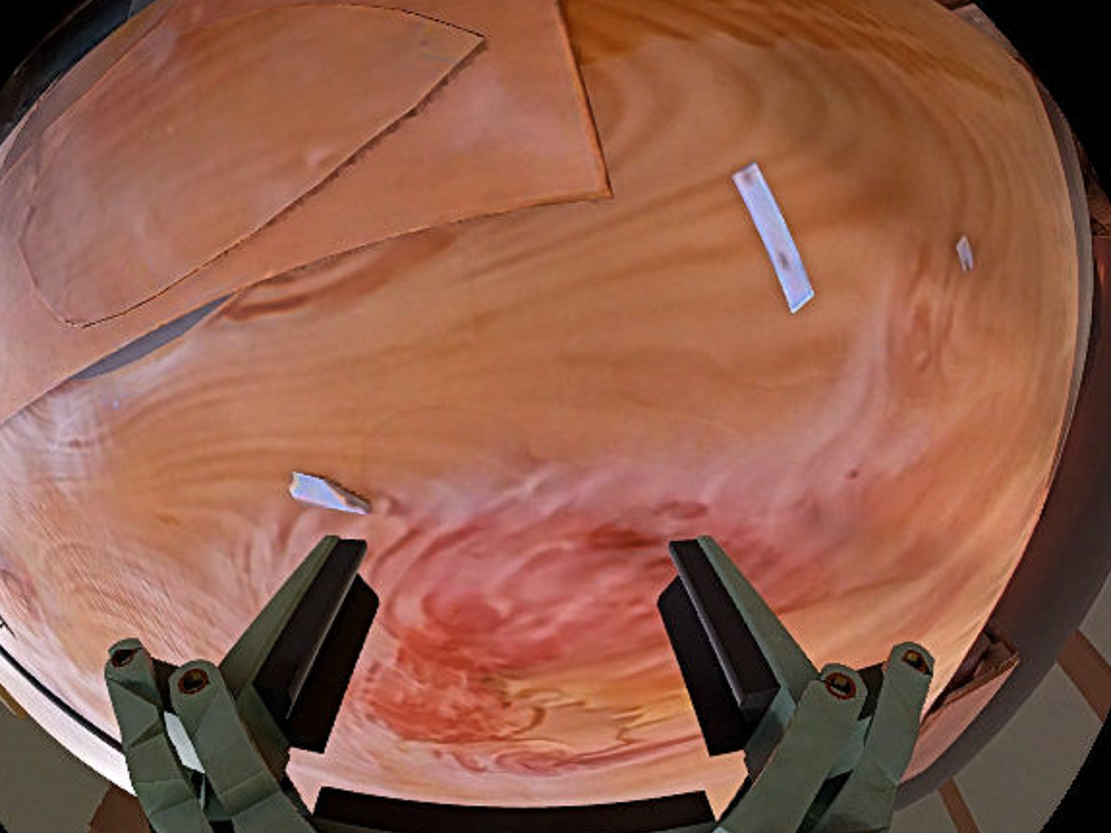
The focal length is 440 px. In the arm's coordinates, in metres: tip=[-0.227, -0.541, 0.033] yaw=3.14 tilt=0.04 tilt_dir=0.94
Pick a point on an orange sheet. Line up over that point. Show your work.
Orange sheet: at (480, 124)
Going straight down, the gripper lands at: (522, 477)
Offset right in the image ≈ -0.014 m
Offset up in the image ≈ 0.126 m
Image right, in the arm's axes = (cos(yaw), sin(yaw)) = (cos(3.14), sin(3.14)) = (-1.000, 0.002)
Image up, in the arm's axes = (-sin(yaw), cos(yaw)) = (-0.002, -1.000)
Move = offset right * image right + offset up * image up = -0.014 * (-1.000, 0.002) + 0.126 * (-0.002, -1.000) = (0.014, -0.126) m
Goal = tip + move = (-0.227, -0.541) + (0.014, -0.126) = (-0.213, -0.667) m
Distance to move = sqrt(0.014^2 + (-0.126)^2) = 0.127 m
Already lined up (within 0.02 m)? 0.127 >= 0.02, so no
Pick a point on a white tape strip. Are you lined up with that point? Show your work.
White tape strip: at (750, 180)
Going straight down, the gripper lands at: (522, 477)
Offset right in the image ≈ 0.081 m
Offset up in the image ≈ 0.112 m
Image right, in the arm's axes = (cos(yaw), sin(yaw)) = (cos(3.14), sin(3.14)) = (-1.000, 0.002)
Image up, in the arm's axes = (-sin(yaw), cos(yaw)) = (-0.002, -1.000)
Move = offset right * image right + offset up * image up = 0.081 * (-1.000, 0.002) + 0.112 * (-0.002, -1.000) = (-0.081, -0.112) m
Goal = tip + move = (-0.227, -0.541) + (-0.081, -0.112) = (-0.308, -0.653) m
Distance to move = sqrt((-0.081)^2 + (-0.112)^2) = 0.138 m
Lined up (within 0.02 m)? 0.138 >= 0.02, so no
